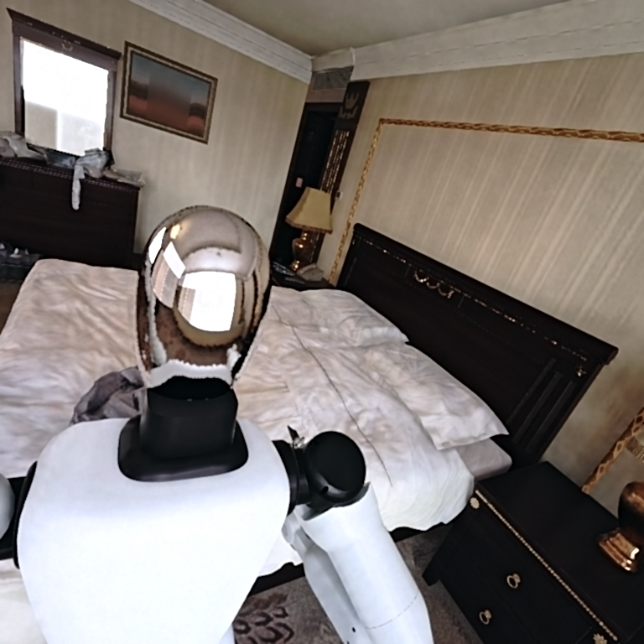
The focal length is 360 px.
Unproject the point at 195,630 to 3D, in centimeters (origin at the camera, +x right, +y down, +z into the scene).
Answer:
(-14.0, 34.1, 39.8)

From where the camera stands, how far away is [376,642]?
45.4cm

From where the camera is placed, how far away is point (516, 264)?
1.88 metres

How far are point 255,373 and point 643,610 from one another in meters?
1.52

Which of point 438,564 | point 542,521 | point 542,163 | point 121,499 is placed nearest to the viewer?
point 121,499

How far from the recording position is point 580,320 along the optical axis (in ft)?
5.31

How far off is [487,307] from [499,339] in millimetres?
180

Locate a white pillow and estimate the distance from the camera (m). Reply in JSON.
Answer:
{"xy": [372, 327], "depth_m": 2.381}

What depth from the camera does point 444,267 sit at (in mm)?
2173

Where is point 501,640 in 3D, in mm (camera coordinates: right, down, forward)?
(653, 1154, 1304)

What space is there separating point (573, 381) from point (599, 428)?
8.83 inches

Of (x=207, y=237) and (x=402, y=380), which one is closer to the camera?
(x=207, y=237)

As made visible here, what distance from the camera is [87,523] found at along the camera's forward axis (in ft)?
1.01

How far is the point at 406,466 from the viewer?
1285 millimetres

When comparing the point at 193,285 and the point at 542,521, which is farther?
the point at 542,521

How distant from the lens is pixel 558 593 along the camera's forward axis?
1.16m

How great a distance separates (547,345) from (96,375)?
6.240 feet

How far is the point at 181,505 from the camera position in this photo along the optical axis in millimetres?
344
